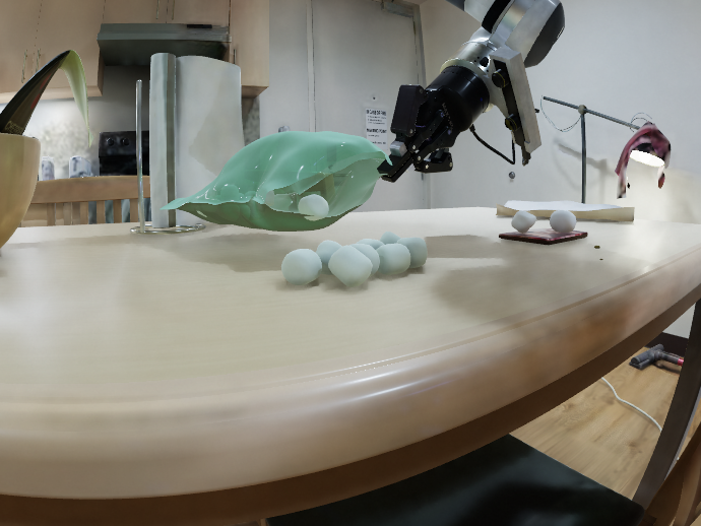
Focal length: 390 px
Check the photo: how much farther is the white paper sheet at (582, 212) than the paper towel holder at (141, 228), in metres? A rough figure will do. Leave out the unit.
0.12
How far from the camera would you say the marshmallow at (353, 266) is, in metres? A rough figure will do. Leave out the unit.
0.24
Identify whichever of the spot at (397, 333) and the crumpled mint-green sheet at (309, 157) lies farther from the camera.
crumpled mint-green sheet at (309, 157)
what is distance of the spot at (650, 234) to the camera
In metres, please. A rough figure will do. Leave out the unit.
0.45
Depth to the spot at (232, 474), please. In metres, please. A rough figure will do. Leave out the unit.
0.11
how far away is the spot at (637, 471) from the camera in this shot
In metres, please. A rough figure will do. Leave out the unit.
0.89
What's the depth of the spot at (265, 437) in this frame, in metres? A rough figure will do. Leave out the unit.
0.11
